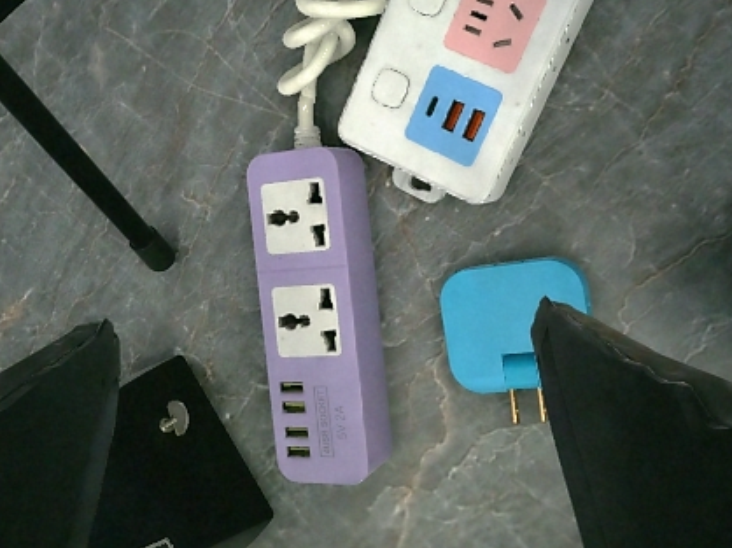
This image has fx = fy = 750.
Along the gripper's pointing direction, how far is the fingertip plane from the long white power strip @ (461, 48)?
=> 18.2cm
How far ahead, along the approach direction, is the purple power strip @ (310, 361) from the gripper fingers?
=> 10.5cm
Left or right of the gripper: the purple power strip @ (310, 361)?
=> Left
Distance the end effector must still advance to come level with the point at (237, 193)?
=> 20.0cm
How far are the gripper fingertips from the point at (580, 237)?
=> 21.7cm
